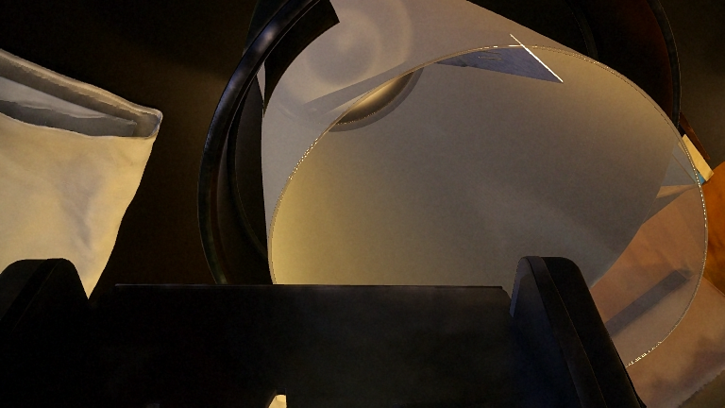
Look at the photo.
Prompt: Is it the case that the point at (49,388) is closer to the camera than the point at (42,77)? (Y/N)
Response: Y.

Prompt: Estimate the true distance between the point at (578,329) and the point at (88,354). Round it.
Response: Roughly 2 inches in a straight line.

Prompt: Which is the far one, the point at (88,354) or the point at (78,28)?
Response: Probably the point at (78,28).

